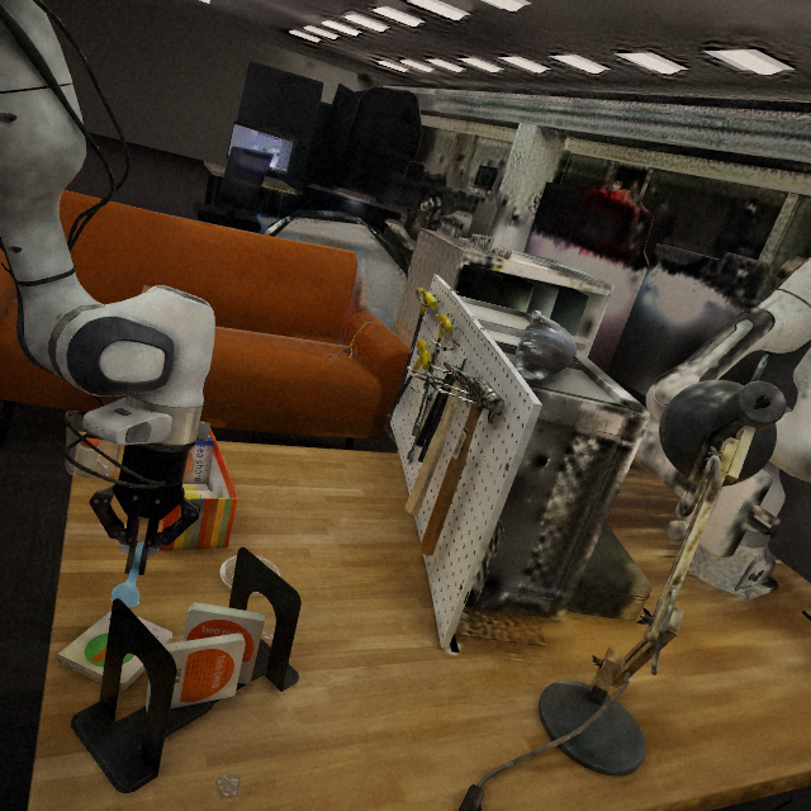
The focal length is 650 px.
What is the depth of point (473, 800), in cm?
72.6
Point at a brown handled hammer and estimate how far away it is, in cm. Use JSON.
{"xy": [446, 498], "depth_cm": 102.2}
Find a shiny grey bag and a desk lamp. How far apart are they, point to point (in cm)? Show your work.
Shiny grey bag: pixel (541, 341), depth ≈ 115.8 cm
Desk lamp: pixel (720, 436), depth ≈ 83.9 cm
Gap in the image plane ≈ 22.4 cm
Depth gap = 115.8 - 83.9 = 31.9 cm
Total distance = sqrt(gap in the image plane^2 + depth gap^2) = sqrt(22.4^2 + 31.9^2) = 39.0 cm
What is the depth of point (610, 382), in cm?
108.5
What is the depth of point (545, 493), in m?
1.017
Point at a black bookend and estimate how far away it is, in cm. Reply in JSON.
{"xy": [127, 768], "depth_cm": 67.4}
